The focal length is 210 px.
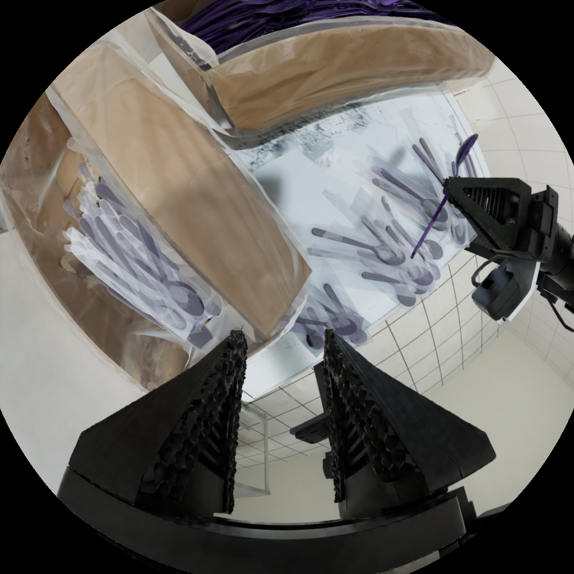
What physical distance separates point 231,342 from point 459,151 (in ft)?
0.750

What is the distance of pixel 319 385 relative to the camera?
0.476m

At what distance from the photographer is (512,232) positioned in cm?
10.3

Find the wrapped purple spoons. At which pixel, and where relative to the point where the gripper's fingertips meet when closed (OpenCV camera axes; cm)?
(108, 246), offset (-21.0, -7.2, 9.4)

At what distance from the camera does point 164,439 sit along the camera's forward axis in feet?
0.091

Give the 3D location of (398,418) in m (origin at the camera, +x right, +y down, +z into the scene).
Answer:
(0.023, 0.027, 0.034)

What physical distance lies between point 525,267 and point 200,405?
0.253 meters

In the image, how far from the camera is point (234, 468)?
61 millimetres

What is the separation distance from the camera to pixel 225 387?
62 mm

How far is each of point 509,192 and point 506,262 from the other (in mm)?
303

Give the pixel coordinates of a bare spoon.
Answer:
(460, 155)

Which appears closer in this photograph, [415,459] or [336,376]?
[415,459]

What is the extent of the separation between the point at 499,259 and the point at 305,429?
58.7 cm

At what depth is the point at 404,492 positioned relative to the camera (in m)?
0.022

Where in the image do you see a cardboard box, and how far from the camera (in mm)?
(256,89), 130 mm

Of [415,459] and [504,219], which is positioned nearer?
[415,459]

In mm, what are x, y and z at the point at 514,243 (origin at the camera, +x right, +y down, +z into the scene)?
(189, -36, 103)

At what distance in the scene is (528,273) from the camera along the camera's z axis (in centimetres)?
10.2

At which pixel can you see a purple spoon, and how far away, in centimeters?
(417,154), 24.9 centimeters

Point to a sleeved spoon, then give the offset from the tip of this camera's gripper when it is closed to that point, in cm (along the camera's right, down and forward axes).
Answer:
[371,253], offset (12.3, -7.4, 19.6)

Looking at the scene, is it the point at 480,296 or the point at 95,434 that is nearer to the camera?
the point at 95,434

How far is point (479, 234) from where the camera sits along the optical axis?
0.144 m
